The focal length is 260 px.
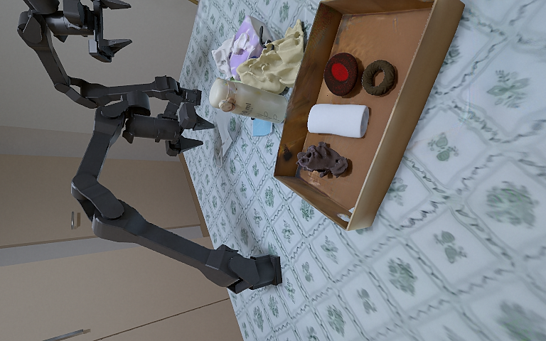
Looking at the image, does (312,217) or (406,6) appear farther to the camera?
(312,217)

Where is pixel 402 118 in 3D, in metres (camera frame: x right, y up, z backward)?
(0.177, 0.071, -0.351)

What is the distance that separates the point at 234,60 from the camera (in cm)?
68.3

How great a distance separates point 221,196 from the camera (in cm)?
87.2

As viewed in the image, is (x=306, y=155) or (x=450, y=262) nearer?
(x=450, y=262)

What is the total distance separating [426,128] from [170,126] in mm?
581

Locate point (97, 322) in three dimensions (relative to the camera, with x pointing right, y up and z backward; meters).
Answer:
(-0.837, -0.725, -1.225)

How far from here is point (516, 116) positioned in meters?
0.28

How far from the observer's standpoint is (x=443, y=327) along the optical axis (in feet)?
1.13

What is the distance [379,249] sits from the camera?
1.361 ft

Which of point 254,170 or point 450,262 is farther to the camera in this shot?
point 254,170

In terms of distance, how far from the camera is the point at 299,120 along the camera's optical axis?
0.53 meters

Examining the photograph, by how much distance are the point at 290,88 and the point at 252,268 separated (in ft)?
1.38

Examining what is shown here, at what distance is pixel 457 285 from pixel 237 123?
0.65 meters

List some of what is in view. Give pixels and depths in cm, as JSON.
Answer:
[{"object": "blue surgical mask", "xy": [257, 128], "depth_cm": 70.6}, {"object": "white cylinder", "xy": [343, 123], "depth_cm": 44.5}, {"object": "brown hair tie", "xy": [367, 74], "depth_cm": 41.7}, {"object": "dark crumpled cloth", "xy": [321, 157], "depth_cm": 48.3}, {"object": "cream bottle", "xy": [254, 104], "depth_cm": 55.0}, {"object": "light grey pouch", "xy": [223, 118], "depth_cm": 83.8}]

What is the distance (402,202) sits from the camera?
380 mm

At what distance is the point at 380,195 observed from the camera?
0.40 m

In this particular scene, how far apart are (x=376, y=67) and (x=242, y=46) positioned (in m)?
0.38
